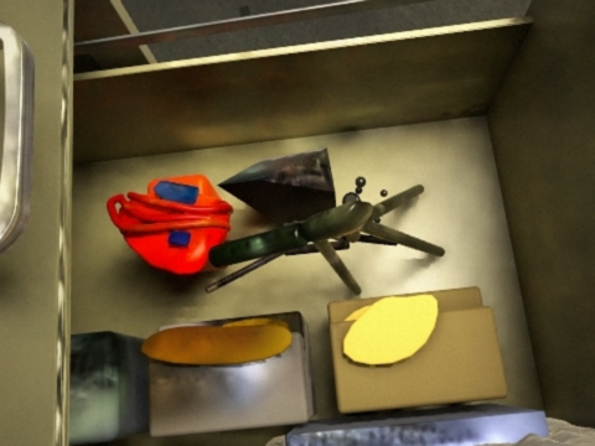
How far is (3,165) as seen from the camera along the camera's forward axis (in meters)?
0.209

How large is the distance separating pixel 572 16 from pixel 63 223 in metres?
0.348

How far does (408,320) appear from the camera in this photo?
44.6 centimetres

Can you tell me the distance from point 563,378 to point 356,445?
0.658ft

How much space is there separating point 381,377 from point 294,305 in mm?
161

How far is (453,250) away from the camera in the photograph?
589mm

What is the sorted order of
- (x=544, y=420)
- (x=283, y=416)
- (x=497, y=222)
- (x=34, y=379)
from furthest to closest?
(x=497, y=222) → (x=283, y=416) → (x=544, y=420) → (x=34, y=379)

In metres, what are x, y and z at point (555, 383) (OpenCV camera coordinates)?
(0.222, 0.138, 0.504)

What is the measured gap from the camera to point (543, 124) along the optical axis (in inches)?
18.37

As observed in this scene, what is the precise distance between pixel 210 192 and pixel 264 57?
133 mm

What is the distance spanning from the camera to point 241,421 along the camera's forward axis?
0.446 m

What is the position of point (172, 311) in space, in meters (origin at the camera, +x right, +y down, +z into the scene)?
(-0.126, 0.090, 0.597)

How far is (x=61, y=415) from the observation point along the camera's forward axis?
28.3 cm

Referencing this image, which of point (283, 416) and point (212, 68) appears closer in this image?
point (283, 416)

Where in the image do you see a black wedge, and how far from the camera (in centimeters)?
(262,187), 49.6 centimeters

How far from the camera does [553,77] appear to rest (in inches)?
17.20

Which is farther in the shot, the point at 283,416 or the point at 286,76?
the point at 286,76

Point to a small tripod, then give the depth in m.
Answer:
(265,244), 0.393 m

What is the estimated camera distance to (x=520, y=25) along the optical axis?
0.466 m
